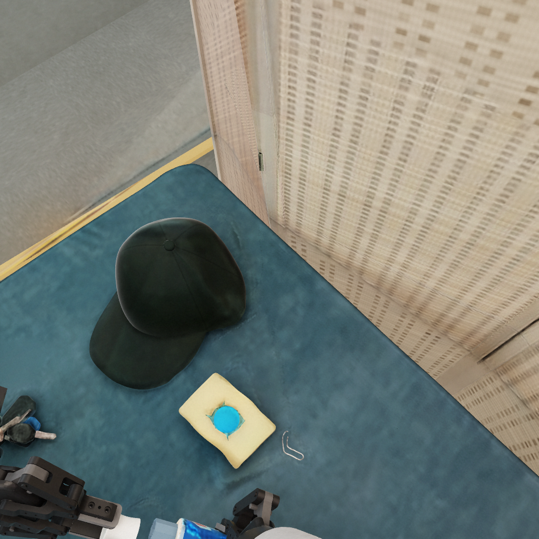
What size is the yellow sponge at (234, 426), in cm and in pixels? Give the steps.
Physical span ≈ 10.9 cm
Endpoints: (197, 389), (256, 448)
Span in pixels = √((256 - 197)² + (448 - 389)²) = 83 px
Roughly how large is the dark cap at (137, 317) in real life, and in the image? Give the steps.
Physical span ≈ 25.5 cm
Endpoints: (91, 358), (224, 243)
Span in pixels = √((224 - 91)² + (358 - 243)²) = 176 px
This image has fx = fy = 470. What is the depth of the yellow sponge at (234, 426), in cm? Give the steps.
Depth = focal length × physical span / span in pixels = 470 × 10.9 / 83 = 61.7 cm
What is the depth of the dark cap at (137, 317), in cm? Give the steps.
Depth = focal length × physical span / span in pixels = 470 × 25.5 / 176 = 68.1 cm
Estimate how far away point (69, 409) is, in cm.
67.2
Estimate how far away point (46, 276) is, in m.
0.768
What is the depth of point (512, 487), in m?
0.615
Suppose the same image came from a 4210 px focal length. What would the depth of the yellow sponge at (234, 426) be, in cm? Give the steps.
Depth = focal length × physical span / span in pixels = 4210 × 10.9 / 83 = 552.9 cm
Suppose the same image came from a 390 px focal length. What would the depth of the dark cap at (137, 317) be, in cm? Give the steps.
Depth = focal length × physical span / span in pixels = 390 × 25.5 / 176 = 56.5 cm
